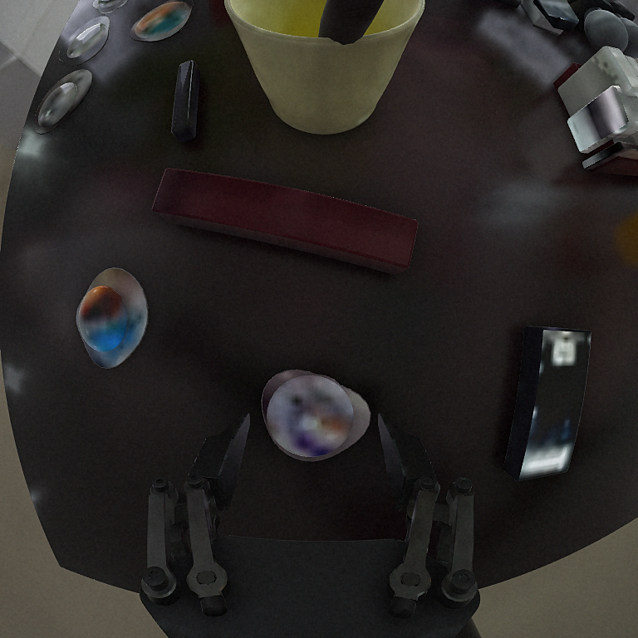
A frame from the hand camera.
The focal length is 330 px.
i need the depth for the point at (473,635)
A. 640 millimetres B. 104 millimetres C. 350 millimetres D. 191 millimetres
=> D
How far do you reckon the point at (353,581) is from the grey oval disc seen at (65,101)?
A. 1060 millimetres B. 372 millimetres C. 628 millimetres D. 1789 millimetres
=> B
How far back from the lens is the dark red case seen at (380,238)?
A. 94 millimetres B. 482 millimetres C. 279 millimetres D. 162 millimetres
=> D
How much distance separates the camera from the orange teal rounded disc seen at (165,24)?
A. 734 millimetres B. 183 millimetres C. 366 millimetres
=> B
How far into the scene is the flat case seen at (540,376), counting from the camera?
A. 122 millimetres B. 172 millimetres
=> B
